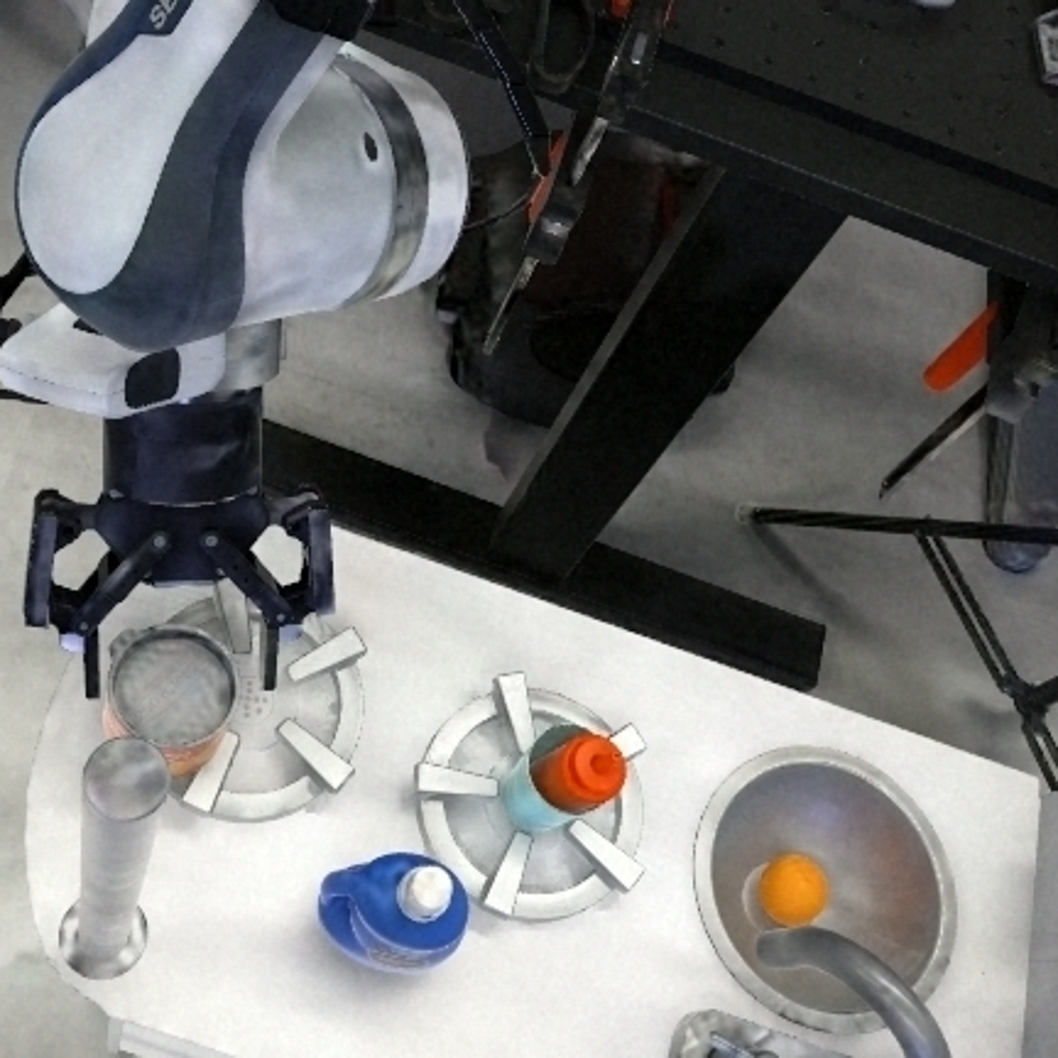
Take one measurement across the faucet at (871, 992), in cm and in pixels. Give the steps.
Physical span ≈ 9.0 cm
Edge pixels: (773, 930), (947, 1041)
Span in the image = √((947 − 773)² + (1041 − 930)²) = 206 px
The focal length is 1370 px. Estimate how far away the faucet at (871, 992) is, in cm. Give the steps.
Distance = focal length × physical span / span in the image = 1370 × 9.0 / 206 = 59.9 cm
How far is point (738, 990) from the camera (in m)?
0.76
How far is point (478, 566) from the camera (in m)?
1.30
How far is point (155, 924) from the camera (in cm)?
71.6
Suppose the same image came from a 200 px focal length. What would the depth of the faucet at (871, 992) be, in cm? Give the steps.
Distance = focal length × physical span / span in the image = 200 × 9.0 / 206 = 8.7 cm
